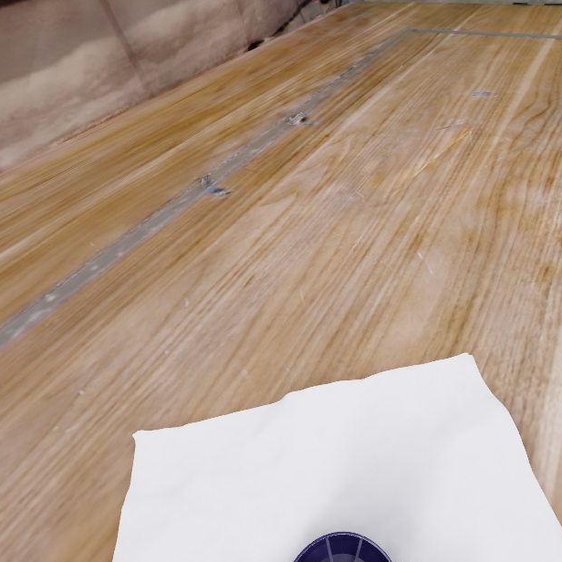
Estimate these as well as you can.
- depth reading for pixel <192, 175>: 409 millimeters
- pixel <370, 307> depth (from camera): 228 millimeters
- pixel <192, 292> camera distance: 280 millimeters
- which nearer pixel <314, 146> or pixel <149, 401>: pixel <149, 401>
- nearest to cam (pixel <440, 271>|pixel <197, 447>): pixel <197, 447>
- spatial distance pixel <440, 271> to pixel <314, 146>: 237 millimeters
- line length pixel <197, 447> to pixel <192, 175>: 303 millimeters
